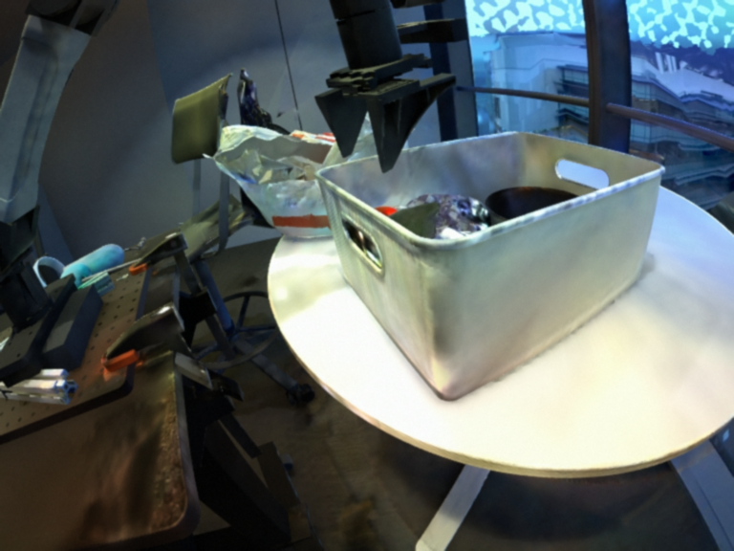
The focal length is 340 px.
Between the white storage bin at [517, 296] and the office chair at [188, 142], the object deeper in the scene is the office chair.
Measured in 3D, the distance from the white storage bin at [517, 296] to the office chair at [188, 142] is 47.9 in.
The distance between the lens and the spot at pixel [398, 46] is 10.9 in.
The z-distance from the camera to the spot at pixel [226, 238] is 38.6 in.
